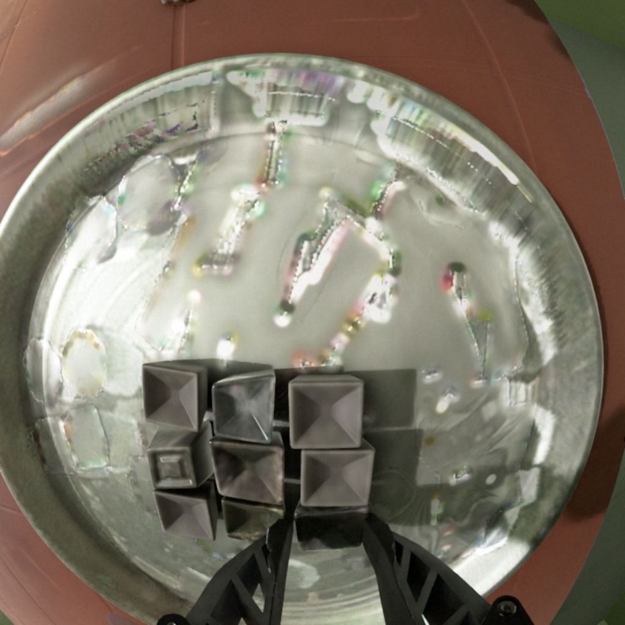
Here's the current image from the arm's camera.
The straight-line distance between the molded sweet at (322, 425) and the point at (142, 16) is 8.4 inches.
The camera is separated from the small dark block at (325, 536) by 4.1 inches.
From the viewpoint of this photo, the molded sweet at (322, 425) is 4.0 inches away.
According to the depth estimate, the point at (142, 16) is 3.9 inches from the camera.
